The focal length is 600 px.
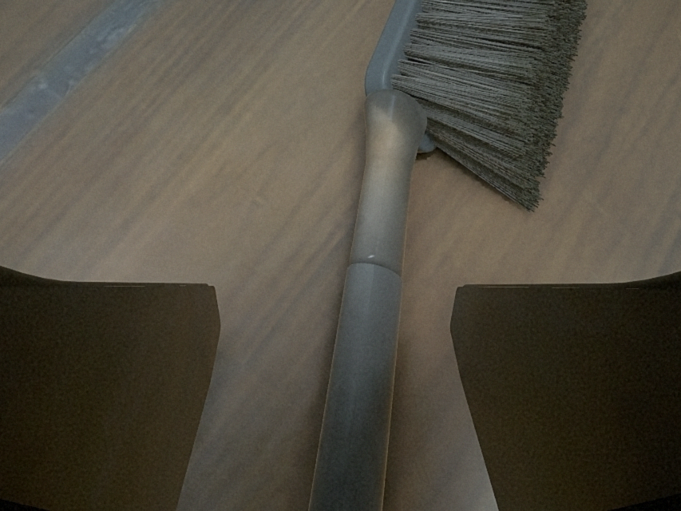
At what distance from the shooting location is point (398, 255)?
15.5cm

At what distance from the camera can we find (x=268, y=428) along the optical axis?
0.166m

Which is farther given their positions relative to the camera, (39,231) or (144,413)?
(39,231)

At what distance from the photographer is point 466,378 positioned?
0.361 ft

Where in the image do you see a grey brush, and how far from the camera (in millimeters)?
(443, 55), 171 millimeters

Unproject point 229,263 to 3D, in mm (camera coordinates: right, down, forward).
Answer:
(-35, 3, 187)

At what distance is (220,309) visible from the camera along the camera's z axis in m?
0.181

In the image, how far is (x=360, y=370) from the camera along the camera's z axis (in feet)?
0.453

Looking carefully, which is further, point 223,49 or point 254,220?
point 223,49

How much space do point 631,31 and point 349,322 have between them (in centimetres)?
15.0

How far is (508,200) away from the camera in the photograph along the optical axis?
18.7cm

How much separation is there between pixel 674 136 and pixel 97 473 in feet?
0.632

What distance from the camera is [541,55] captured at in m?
0.175

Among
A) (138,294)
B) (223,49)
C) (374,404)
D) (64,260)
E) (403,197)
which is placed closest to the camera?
(138,294)

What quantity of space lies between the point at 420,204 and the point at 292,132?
5.1cm

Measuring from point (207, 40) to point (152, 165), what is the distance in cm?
5.5

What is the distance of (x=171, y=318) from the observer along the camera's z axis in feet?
0.286

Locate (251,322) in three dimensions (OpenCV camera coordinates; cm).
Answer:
(-2.6, 2.0, 17.9)
